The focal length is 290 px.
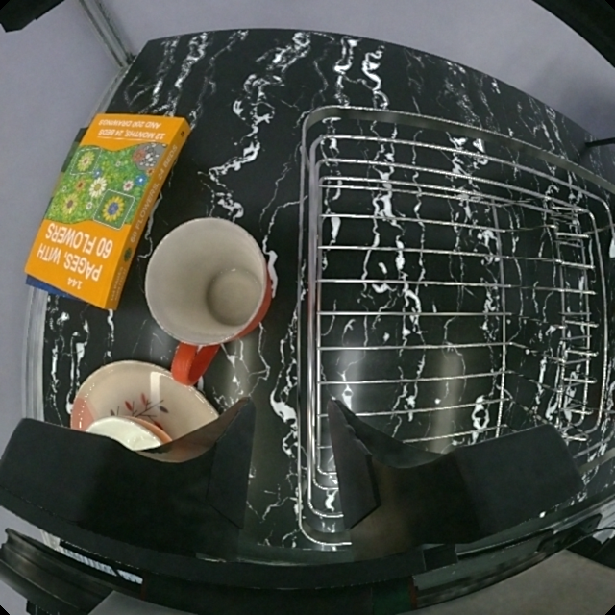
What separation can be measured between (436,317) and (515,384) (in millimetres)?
140

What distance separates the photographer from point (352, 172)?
0.955 feet

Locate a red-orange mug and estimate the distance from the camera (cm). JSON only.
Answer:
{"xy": [197, 279], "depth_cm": 25.0}

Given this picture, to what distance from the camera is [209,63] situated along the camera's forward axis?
299mm

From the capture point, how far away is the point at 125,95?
0.961 ft

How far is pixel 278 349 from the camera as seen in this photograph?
27.5cm

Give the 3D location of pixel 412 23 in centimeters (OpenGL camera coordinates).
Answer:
(15.9, 42.9, -27.7)

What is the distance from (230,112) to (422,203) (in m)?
0.249

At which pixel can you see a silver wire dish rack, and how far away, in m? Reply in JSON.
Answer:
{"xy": [458, 127], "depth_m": 0.181}

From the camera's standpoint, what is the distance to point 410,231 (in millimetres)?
288

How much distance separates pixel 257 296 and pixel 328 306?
0.068 meters

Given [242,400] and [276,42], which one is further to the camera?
[276,42]

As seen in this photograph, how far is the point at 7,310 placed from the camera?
25.1 cm

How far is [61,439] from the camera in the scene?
0.028m

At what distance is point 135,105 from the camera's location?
292 millimetres

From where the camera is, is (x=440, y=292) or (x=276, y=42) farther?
(x=276, y=42)

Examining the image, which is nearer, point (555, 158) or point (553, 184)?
point (555, 158)

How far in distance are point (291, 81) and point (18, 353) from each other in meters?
0.532

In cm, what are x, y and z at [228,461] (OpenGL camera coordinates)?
(-2.6, -5.1, -8.7)
